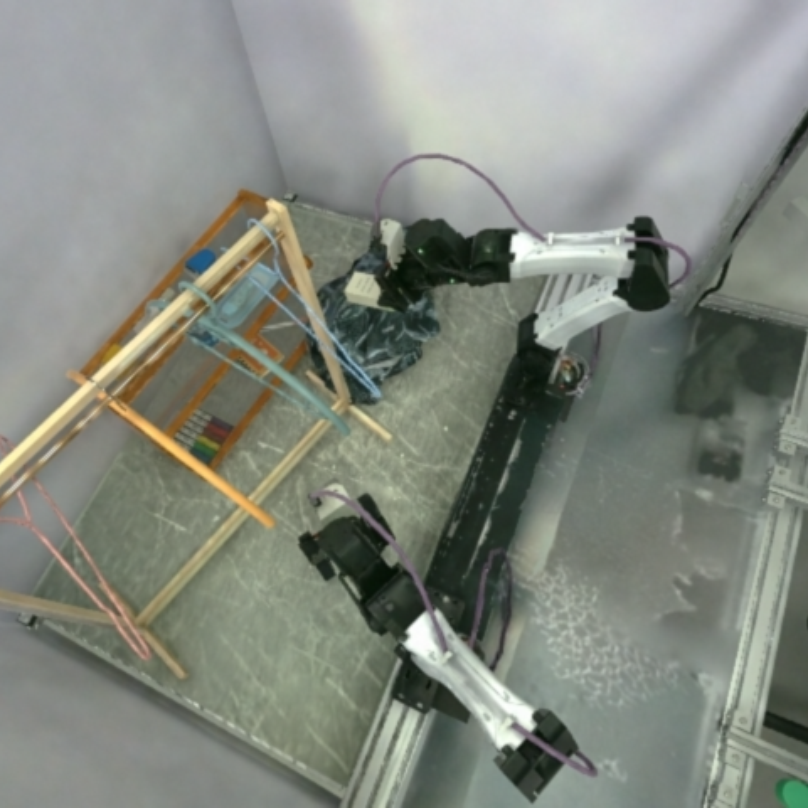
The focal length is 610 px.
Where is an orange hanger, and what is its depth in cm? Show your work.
Position in the image: (266, 520)
Edge pixels: (68, 370), (276, 524)
Size in pixels = √((276 - 68)² + (524 - 370)²) = 259 px
Real size ≈ 36.2 cm
Distance = focal length × real size / size in pixels = 610 × 36.2 / 259 = 85.3 cm
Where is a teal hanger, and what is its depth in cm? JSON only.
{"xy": [204, 322], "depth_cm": 81.4}
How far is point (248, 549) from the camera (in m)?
1.21
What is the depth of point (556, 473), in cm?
119.4
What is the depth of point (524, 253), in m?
0.94
